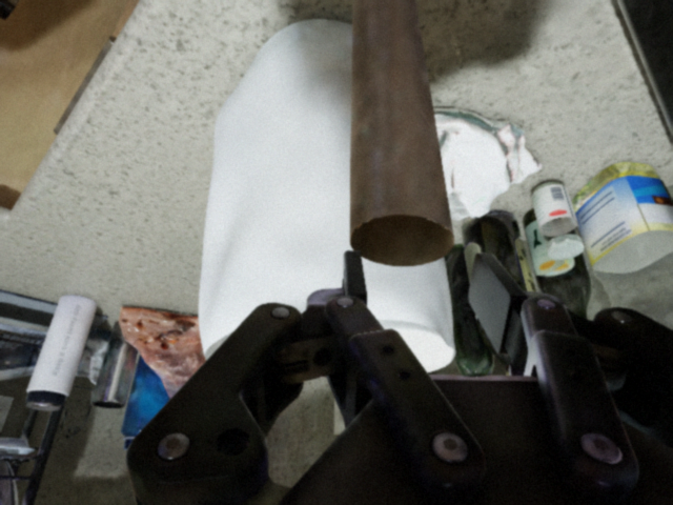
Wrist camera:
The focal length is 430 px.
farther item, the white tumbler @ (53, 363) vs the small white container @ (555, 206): The white tumbler.
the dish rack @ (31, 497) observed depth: 80 centimetres.
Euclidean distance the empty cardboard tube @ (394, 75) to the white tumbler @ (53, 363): 89 centimetres.
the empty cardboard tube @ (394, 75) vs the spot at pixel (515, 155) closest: The empty cardboard tube @ (394, 75).
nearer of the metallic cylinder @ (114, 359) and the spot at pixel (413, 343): The spot at pixel (413, 343).
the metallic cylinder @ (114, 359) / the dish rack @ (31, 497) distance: 28 centimetres.
